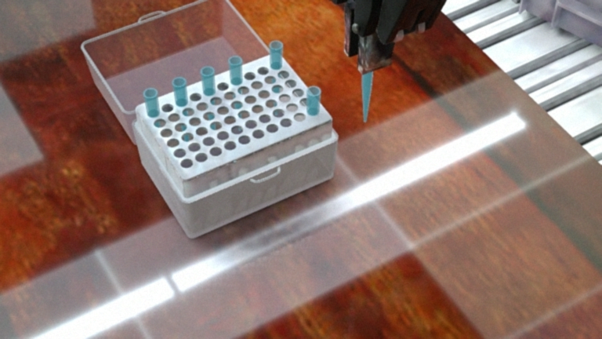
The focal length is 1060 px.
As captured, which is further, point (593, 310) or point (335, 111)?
point (335, 111)

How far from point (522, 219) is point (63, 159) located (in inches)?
12.97

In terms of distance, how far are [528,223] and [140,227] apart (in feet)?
0.88

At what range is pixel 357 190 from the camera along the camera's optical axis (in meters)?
0.75

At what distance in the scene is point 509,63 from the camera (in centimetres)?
83.8

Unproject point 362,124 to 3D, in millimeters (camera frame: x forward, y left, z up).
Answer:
(794, -46, 34)

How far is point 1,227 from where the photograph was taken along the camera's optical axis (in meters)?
0.73

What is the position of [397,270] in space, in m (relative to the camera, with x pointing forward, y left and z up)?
(0.705, -0.064, -0.067)

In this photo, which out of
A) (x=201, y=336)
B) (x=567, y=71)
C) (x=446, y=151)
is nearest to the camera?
(x=201, y=336)

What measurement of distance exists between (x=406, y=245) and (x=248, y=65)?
0.553 ft

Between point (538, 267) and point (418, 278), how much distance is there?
0.08 m

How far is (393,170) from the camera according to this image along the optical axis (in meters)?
0.76

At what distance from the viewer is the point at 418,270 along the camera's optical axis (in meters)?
0.70

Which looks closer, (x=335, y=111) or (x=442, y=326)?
(x=442, y=326)

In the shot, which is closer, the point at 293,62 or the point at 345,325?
the point at 345,325

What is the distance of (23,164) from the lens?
76.7 centimetres

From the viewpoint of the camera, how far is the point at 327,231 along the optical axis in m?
0.73

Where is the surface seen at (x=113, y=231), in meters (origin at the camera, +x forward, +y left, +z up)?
(0.727, 0.128, -0.043)

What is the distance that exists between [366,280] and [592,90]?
0.26 m

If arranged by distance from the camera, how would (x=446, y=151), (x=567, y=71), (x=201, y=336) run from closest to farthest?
(x=201, y=336)
(x=446, y=151)
(x=567, y=71)

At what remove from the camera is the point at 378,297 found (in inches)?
27.22

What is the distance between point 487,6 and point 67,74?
13.66 inches

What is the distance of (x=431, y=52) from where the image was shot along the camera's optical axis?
0.85 m
